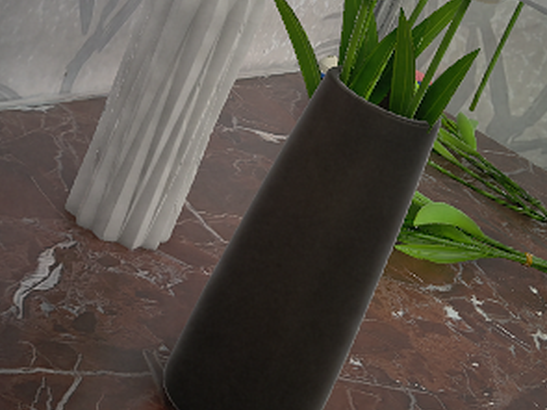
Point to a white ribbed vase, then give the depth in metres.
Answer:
(184, 84), 0.853 metres

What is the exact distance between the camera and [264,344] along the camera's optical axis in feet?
2.32

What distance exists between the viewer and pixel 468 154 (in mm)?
1475

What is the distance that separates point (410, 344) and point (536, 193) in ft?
1.79

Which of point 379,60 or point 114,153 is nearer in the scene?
point 379,60

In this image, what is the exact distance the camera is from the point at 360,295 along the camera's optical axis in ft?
2.34

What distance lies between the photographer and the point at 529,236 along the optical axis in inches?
51.20

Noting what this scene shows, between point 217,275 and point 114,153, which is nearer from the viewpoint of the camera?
point 217,275

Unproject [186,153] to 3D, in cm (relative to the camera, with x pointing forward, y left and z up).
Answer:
(88.8, 6.0, 3.6)

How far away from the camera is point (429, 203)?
1102mm

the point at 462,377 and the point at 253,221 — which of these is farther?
the point at 462,377

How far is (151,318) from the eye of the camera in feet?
2.73

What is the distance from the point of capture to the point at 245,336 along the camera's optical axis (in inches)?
27.98

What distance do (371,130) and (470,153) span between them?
2.599 feet

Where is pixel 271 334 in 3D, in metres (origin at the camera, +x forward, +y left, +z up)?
(0.706, 0.001, -0.072)

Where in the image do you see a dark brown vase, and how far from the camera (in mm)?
[340,214], 684 mm

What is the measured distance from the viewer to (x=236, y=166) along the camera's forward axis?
1134mm

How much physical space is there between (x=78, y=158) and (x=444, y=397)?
340 millimetres

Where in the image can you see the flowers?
(419, 229)

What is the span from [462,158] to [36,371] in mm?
821
